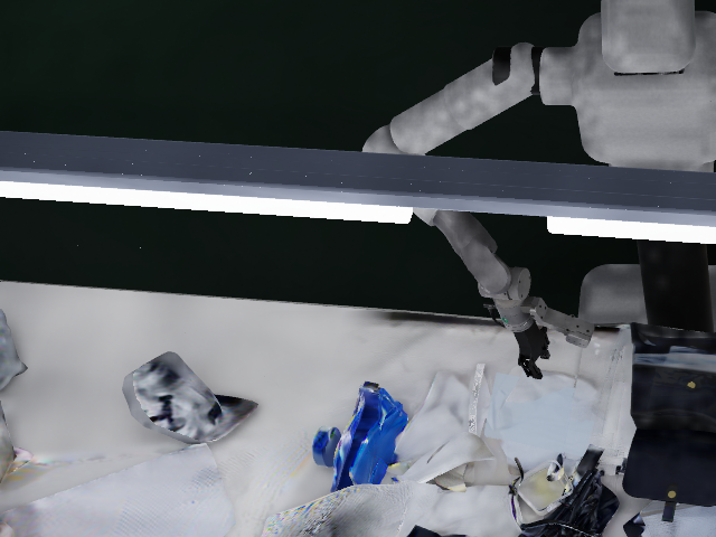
- I want to know how far the spot at pixel [515, 387] is from the camera. A rough figure will do.
- 14 feet.
- I want to know how far the loose black strips @ [596, 451] is from the camera. A rough figure will do.
- 14 feet.
- I want to know how far the pale blue sheet @ [531, 423] is from the camera. A rough figure will do.
- 14 feet.
- I want to know how far the spot at pixel [430, 404] is from the camera. A rough figure will do.
- 14 feet.
- I want to know how far the spot at pixel [593, 290] is from the camera. A rough figure will do.
- 17 feet.
- I want to know how far the spot at pixel [172, 386] is from the camera. A rough figure will do.
- 15 feet.
- How far is it from the spot at pixel [593, 290] over to the loose black strips @ [596, 451]? A rough figure will do.
- 3 feet.
- Has the spot at pixel [705, 479] got more than 7.8 feet of space between it and the camera? Answer yes or no.
- Yes.
